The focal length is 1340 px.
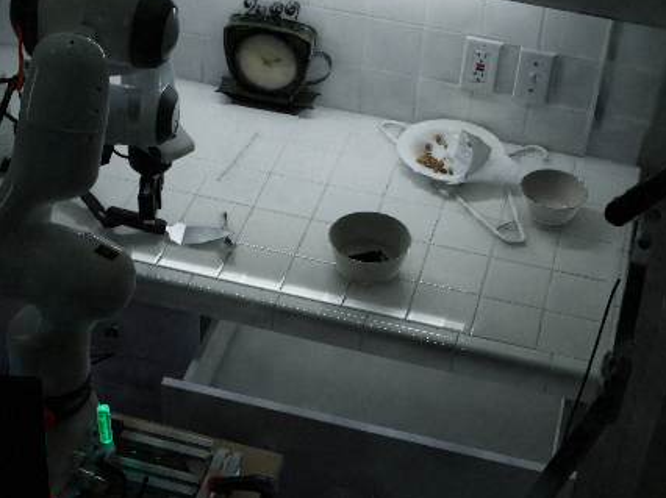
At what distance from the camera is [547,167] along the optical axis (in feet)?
8.573

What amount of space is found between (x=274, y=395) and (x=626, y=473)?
113.0 cm

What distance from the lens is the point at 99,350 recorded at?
8.012 feet

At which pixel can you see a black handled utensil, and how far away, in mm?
[174, 233], 2373 mm

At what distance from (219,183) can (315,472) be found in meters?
0.605

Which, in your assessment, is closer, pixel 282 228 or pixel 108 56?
pixel 108 56

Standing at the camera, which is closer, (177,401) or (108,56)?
(108,56)

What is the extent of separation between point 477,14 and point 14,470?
1.372m

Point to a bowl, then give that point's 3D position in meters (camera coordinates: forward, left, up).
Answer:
(346, 233), at (2.360, -0.023, 0.028)

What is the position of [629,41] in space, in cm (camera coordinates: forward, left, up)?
(248.0, -54.7, 38.4)

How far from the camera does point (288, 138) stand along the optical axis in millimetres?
2638

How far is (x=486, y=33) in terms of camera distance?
2.536 metres

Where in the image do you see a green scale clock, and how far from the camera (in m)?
[285, 61], 2.636 m

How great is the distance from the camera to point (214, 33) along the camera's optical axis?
2.691 metres

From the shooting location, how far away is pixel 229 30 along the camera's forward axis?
262.6 cm

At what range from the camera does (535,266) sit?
2.377 m

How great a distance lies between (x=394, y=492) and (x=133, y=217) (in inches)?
26.00

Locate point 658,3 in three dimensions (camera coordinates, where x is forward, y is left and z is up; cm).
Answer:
(208.1, -50.5, 38.0)

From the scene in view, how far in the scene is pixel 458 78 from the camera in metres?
2.611
